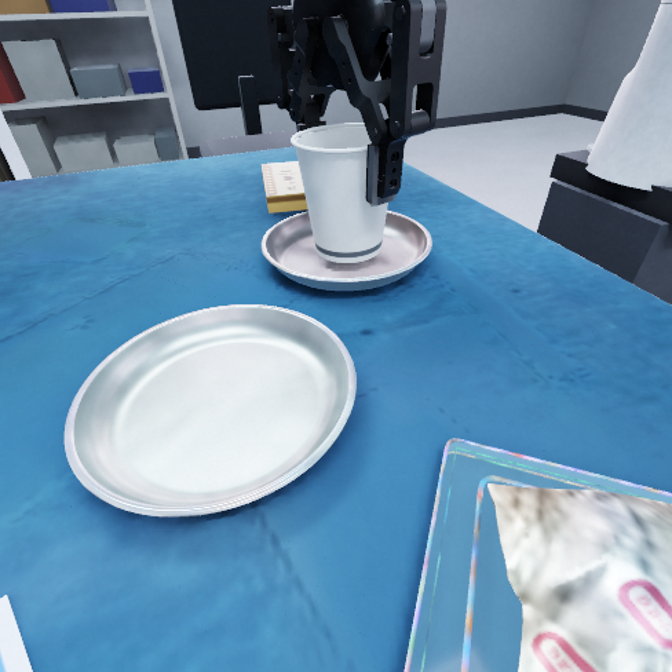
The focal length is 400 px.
The plate @ (x=278, y=389) further away than the white cup @ (x=360, y=225)? Return a boolean. -> False
The spot at (x=547, y=271) further away than the spot at (x=215, y=149)? Return a boolean. -> False
The spot at (x=160, y=316) further away than the spot at (x=383, y=57)? Return a boolean. -> True
